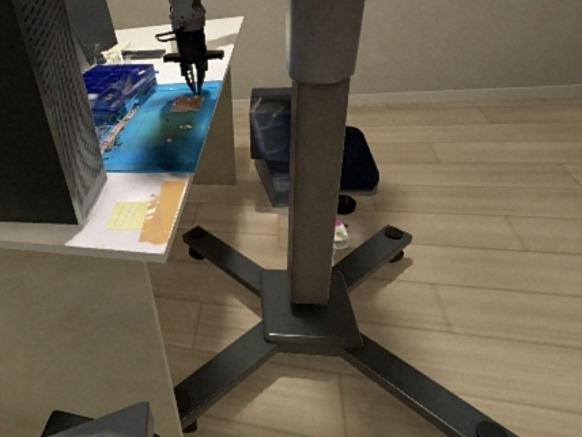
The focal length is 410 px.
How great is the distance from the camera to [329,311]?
54.21 inches

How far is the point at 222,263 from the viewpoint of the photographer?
4.992 ft

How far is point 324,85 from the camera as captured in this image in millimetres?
906

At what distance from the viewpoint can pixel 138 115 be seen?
929mm

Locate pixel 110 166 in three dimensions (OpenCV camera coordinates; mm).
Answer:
(-350, -99, 740)

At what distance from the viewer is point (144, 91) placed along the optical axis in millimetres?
994

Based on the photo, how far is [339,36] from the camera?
0.828 m

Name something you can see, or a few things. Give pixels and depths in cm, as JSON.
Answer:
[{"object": "blue mat", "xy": [144, 130], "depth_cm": 86.6}]

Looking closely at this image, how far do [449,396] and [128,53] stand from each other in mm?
1328

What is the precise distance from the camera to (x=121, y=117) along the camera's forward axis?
35.75 inches

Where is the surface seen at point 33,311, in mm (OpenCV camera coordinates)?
(-532, 202, 758)

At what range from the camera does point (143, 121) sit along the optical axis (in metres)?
0.899

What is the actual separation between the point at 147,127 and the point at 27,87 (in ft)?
1.410

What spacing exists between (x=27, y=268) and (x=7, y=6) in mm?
492
